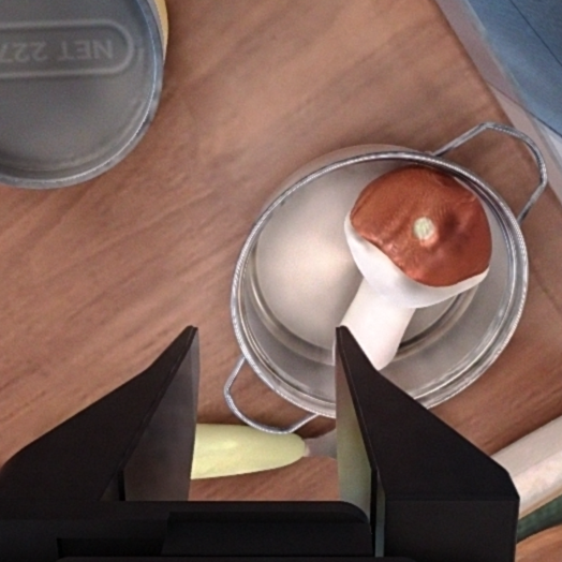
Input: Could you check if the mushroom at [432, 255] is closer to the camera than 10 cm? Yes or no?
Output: no
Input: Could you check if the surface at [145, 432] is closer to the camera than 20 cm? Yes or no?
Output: yes
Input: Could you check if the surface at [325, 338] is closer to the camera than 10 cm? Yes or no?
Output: no
